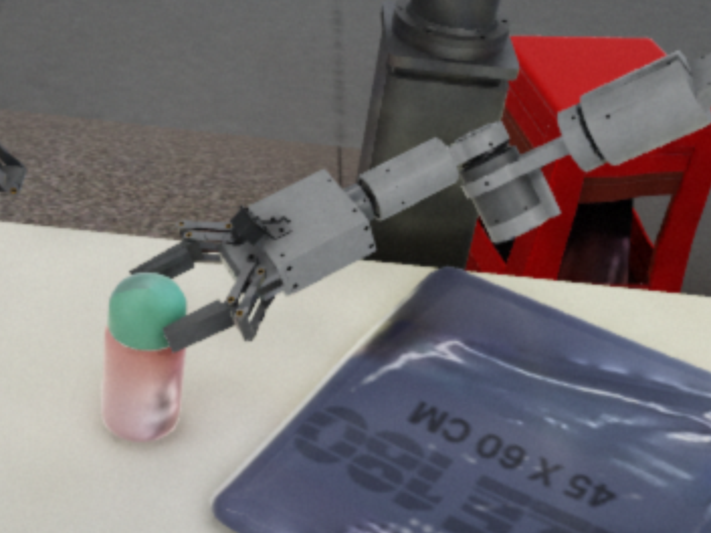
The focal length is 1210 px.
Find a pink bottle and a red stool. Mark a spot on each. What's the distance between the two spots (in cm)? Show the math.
Pink bottle: pixel (126, 394), depth ≈ 107.7 cm
Red stool: pixel (635, 164), depth ≈ 223.0 cm
Gap in the image plane ≈ 79.9 cm
Depth gap = 223.0 - 107.7 = 115.3 cm
Straight-line distance = √(gap in the image plane² + depth gap²) = √(79.9² + 115.3²) = 140.3 cm
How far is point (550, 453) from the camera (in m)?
1.120
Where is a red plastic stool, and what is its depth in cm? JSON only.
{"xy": [625, 188], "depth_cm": 225.6}
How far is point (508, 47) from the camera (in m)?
1.386
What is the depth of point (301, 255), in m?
1.060
